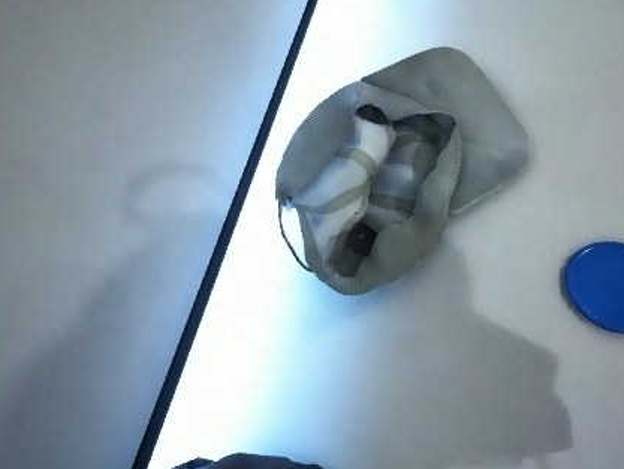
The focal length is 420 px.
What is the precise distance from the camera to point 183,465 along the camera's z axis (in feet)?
1.094

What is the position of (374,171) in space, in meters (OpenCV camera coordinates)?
(0.060, -0.060, 0.404)

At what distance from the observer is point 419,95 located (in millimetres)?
433

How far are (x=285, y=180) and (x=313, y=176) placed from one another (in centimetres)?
2.7

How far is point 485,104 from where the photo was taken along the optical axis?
437 millimetres

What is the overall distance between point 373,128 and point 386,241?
0.118 metres

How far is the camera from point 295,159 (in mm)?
405

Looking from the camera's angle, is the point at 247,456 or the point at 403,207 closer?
the point at 247,456

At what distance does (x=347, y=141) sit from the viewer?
41.5 centimetres

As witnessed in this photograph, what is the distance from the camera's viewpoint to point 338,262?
38.4 centimetres

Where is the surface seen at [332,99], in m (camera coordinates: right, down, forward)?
(0.021, -0.137, 0.430)

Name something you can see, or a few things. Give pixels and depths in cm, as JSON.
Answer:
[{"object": "grey cap", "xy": [374, 204], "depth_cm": 42.5}]

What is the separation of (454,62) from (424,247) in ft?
0.681

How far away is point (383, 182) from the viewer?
16.66 inches

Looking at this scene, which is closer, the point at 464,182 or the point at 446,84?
the point at 464,182

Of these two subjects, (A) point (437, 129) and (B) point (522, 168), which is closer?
(B) point (522, 168)

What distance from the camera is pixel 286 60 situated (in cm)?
45.9

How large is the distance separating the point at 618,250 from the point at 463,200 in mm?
135
